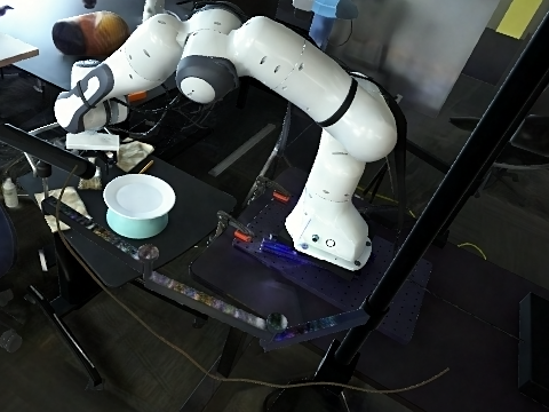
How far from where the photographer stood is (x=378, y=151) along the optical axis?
2.757 ft

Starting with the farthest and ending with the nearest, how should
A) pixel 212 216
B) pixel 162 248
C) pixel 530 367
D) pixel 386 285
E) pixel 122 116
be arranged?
pixel 212 216 > pixel 162 248 > pixel 122 116 > pixel 530 367 > pixel 386 285

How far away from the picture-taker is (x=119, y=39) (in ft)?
7.34

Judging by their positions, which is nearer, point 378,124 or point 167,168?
point 378,124

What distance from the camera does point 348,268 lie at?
105.3 centimetres

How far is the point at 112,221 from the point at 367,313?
2.384ft

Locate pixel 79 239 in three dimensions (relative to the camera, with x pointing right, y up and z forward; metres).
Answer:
(-0.509, -0.088, 1.119)

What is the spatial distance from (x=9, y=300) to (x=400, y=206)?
1.54 metres

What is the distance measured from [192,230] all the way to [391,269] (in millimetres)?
675

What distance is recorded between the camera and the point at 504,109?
54.0 cm

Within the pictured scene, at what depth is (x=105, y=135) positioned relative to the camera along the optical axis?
1160 millimetres

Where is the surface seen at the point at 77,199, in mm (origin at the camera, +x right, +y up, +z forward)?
(-563, 18, 1222)

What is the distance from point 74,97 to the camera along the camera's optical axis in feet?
3.18

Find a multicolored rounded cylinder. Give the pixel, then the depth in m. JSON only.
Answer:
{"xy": [70, 36], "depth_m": 2.133}

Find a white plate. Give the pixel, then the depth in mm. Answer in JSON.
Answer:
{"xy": [150, 195], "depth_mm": 1213}

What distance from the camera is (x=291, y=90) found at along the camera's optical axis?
0.83 metres

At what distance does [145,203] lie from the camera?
1.18m

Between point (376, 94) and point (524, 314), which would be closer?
point (376, 94)

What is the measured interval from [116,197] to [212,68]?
54.6 cm
